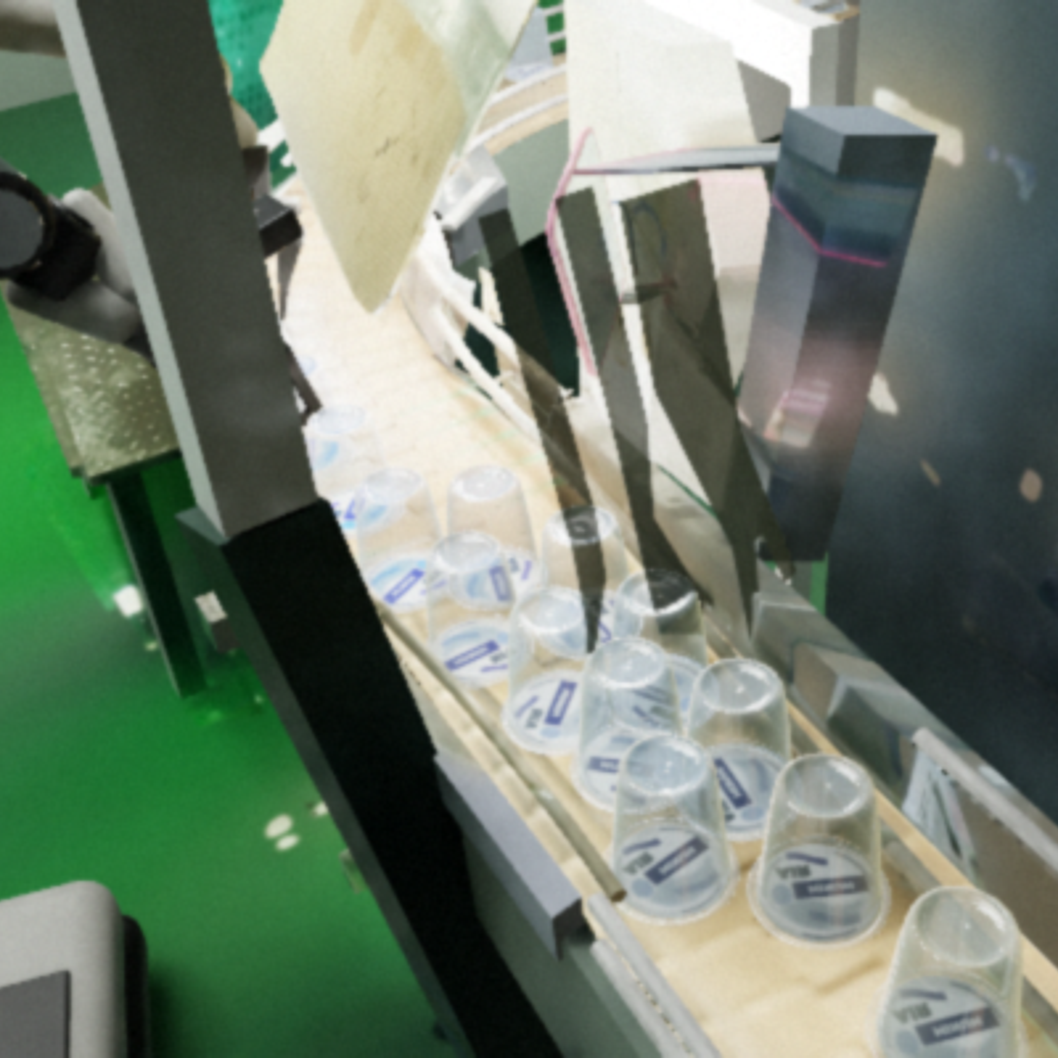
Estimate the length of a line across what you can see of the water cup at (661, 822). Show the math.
Physical size ≈ 9.4 cm
Edges: (642, 741), (687, 925)
Apparent size = sqrt((687 - 642)^2 + (925 - 741)^2) = 189 px
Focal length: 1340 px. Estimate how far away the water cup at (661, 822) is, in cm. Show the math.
Distance from the camera = focal length * physical size / apparent size = 1340 * 9.4 / 189 = 66.6 cm
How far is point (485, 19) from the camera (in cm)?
80.4
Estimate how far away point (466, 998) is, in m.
0.843
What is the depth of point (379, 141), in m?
0.928
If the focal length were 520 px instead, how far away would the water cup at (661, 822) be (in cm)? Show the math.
Distance from the camera = focal length * physical size / apparent size = 520 * 9.4 / 189 = 25.9 cm
